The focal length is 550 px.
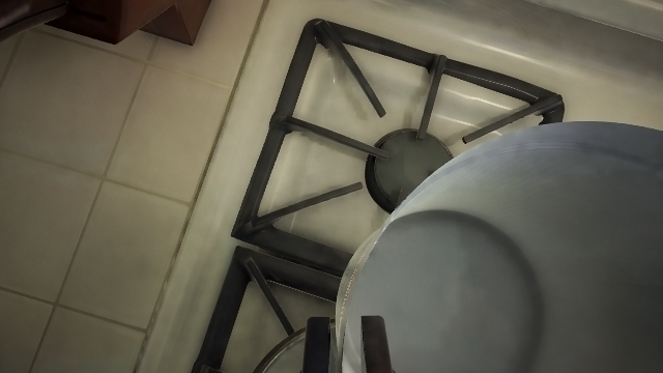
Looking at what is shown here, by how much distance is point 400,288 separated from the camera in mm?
336

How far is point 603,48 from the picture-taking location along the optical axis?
0.517 metres

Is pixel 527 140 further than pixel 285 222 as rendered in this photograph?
No

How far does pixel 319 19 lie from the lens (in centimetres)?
52.8

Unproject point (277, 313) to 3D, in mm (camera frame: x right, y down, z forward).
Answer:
(-45, 104, 451)

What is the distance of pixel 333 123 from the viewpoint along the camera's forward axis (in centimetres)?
52.9

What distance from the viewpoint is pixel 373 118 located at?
533mm

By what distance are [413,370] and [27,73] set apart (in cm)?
41.4

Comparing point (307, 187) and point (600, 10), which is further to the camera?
point (307, 187)

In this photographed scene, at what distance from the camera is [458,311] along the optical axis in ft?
1.099

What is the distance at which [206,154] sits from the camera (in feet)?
1.591

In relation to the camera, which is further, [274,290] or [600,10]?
[274,290]

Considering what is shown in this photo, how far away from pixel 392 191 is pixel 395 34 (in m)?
0.156

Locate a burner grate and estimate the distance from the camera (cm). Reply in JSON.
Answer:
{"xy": [254, 265], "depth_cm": 45.8}

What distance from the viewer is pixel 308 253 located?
1.581 feet

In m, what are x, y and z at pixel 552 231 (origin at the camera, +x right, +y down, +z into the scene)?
(0.112, 0.023, 0.279)

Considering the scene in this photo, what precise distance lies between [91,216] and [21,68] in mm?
148

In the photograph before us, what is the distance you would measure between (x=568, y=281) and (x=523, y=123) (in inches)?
10.58
